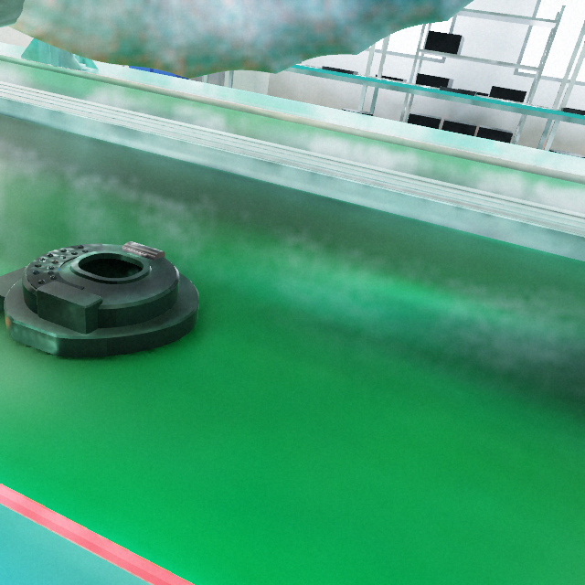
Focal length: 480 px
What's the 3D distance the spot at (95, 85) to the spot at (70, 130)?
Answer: 34.0 centimeters
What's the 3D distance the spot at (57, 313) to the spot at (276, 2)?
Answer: 9.0 centimeters
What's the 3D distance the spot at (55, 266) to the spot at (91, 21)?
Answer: 6.3 centimeters
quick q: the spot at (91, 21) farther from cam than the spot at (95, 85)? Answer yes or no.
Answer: no
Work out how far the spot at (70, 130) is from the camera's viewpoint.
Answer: 35.4 centimeters
